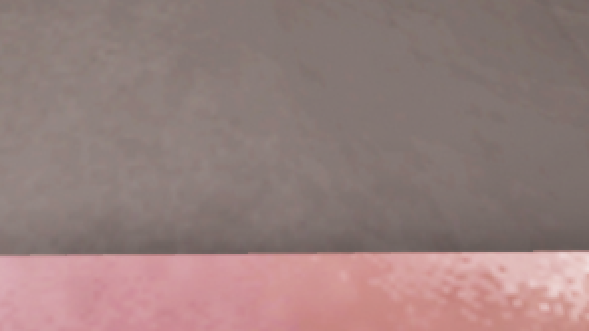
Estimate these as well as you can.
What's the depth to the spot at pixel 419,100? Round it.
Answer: 16 cm
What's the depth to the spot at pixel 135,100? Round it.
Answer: 16 cm
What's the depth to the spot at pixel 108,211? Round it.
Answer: 14 cm
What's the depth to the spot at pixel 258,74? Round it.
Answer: 16 cm
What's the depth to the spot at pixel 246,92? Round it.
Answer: 16 cm
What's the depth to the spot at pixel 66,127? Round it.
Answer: 15 cm
